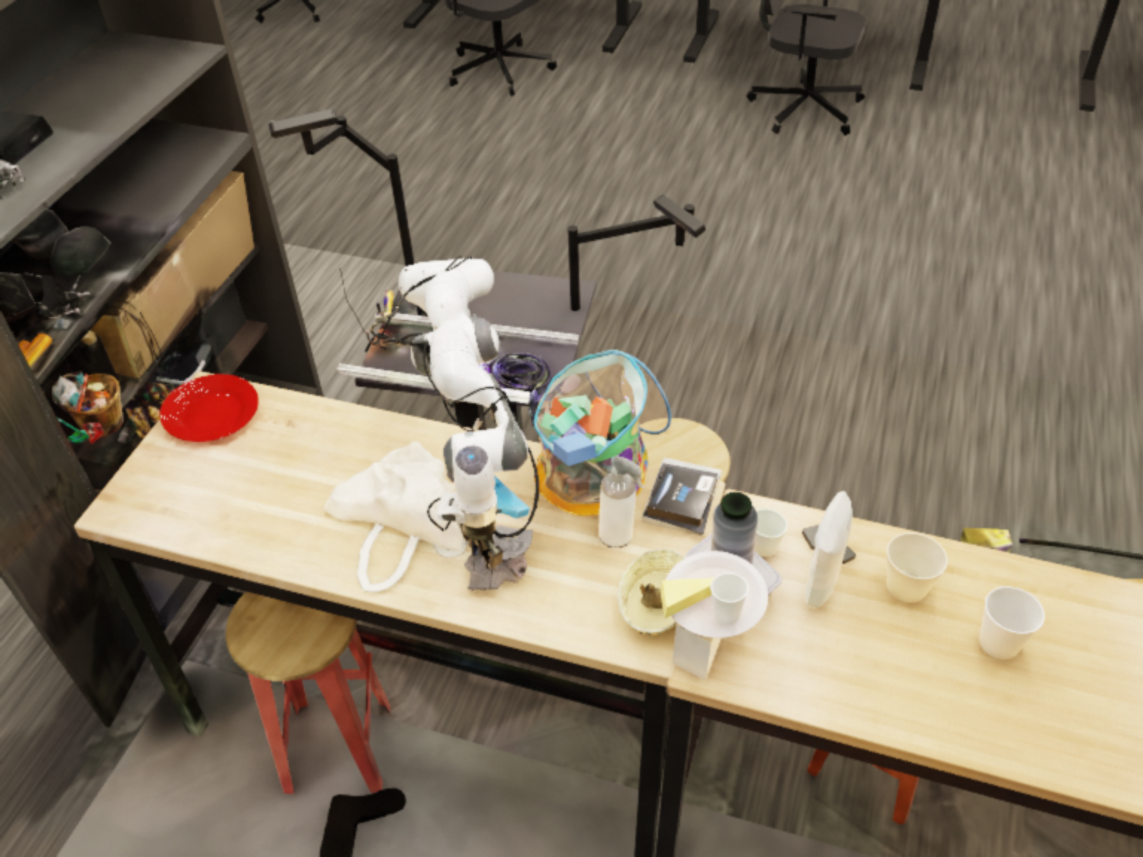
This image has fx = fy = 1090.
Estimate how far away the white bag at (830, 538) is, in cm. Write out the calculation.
Real size: about 28.2 cm
Edges: (812, 608), (844, 491)
Apparent size = sqrt((844 - 812)^2 + (608 - 491)^2) = 121 px
Depth = focal length * real size / apparent size = 1090 * 28.2 / 121 = 254.0 cm
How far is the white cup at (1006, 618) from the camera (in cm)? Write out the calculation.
Real size: about 15.5 cm
Edges: (982, 647), (1029, 593)
Apparent size = sqrt((1029 - 982)^2 + (647 - 593)^2) = 72 px
Depth = focal length * real size / apparent size = 1090 * 15.5 / 72 = 234.7 cm
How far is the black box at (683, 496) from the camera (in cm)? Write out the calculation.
Real size: about 14.0 cm
Edges: (653, 489), (709, 502)
Apparent size = sqrt((709 - 653)^2 + (502 - 489)^2) = 57 px
Depth = focal length * real size / apparent size = 1090 * 14.0 / 57 = 267.7 cm
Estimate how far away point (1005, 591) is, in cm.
237.6
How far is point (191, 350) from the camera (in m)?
3.917
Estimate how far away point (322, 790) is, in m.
3.280
